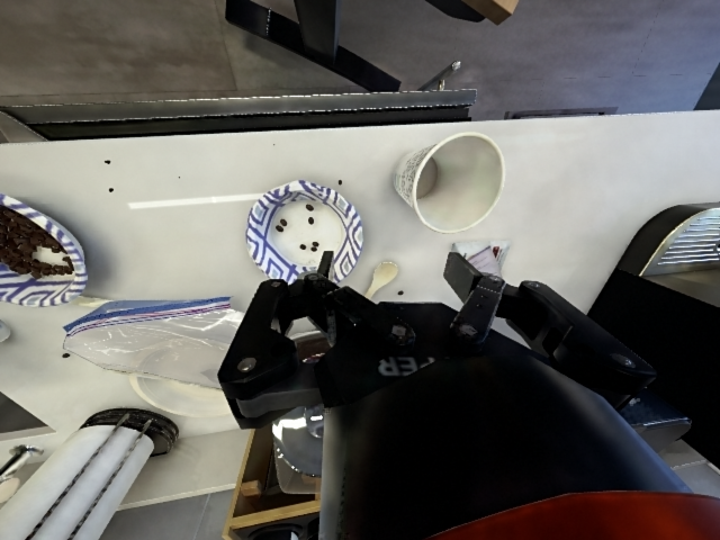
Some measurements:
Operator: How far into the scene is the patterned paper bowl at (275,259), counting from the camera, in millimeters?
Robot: 306
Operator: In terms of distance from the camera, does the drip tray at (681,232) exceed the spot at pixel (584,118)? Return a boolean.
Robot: True
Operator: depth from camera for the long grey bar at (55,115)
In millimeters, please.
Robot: 259
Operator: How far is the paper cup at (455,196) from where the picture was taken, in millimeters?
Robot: 257
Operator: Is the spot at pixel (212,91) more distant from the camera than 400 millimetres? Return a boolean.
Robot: True
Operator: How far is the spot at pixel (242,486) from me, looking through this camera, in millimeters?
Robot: 332
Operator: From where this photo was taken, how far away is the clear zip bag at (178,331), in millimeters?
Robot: 298
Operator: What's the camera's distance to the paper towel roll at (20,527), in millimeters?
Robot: 280
